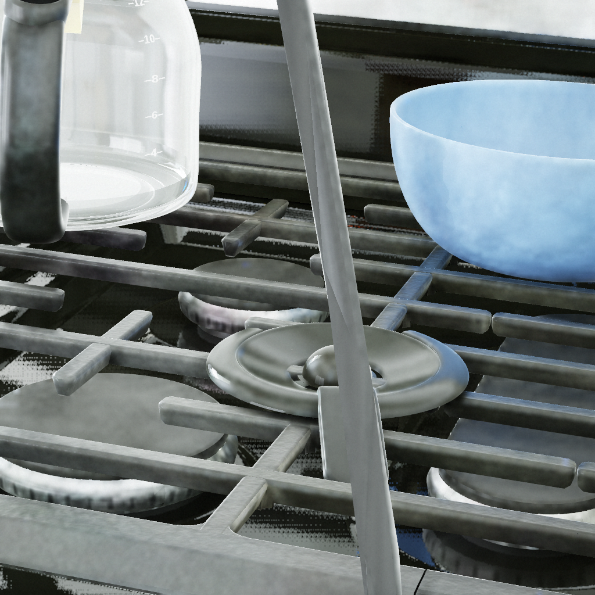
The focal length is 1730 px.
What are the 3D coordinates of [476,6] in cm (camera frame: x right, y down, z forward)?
(10.4, -16.9, 100.6)

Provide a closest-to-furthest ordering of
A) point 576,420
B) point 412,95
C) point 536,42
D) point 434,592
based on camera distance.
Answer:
point 434,592 → point 576,420 → point 412,95 → point 536,42

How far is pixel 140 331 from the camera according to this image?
753 mm

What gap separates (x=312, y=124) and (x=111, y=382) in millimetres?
568

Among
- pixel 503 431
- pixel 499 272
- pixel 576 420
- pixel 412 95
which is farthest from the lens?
pixel 412 95

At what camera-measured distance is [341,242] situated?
210mm

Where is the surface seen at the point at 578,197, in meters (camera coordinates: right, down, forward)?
(0.125, -0.045, 0.772)

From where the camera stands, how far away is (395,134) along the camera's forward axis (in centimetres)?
82.9

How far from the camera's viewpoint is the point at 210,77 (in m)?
1.08

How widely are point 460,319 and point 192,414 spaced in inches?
6.66

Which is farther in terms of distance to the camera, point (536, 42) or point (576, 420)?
point (536, 42)

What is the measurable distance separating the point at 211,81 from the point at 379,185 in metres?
0.16

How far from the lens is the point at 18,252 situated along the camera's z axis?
0.84 metres

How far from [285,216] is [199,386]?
9.58 inches

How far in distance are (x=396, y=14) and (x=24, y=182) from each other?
1.036 ft

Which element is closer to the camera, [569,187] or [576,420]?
[576,420]

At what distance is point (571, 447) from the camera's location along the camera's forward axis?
72.4cm

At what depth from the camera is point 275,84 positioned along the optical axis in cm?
107.4

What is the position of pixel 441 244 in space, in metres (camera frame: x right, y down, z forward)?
(0.070, -0.025, 0.836)

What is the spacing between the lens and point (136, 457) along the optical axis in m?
0.61

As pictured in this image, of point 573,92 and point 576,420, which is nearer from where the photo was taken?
point 576,420

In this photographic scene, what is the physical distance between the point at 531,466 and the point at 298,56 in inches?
16.96

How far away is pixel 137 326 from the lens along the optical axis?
2.446 ft
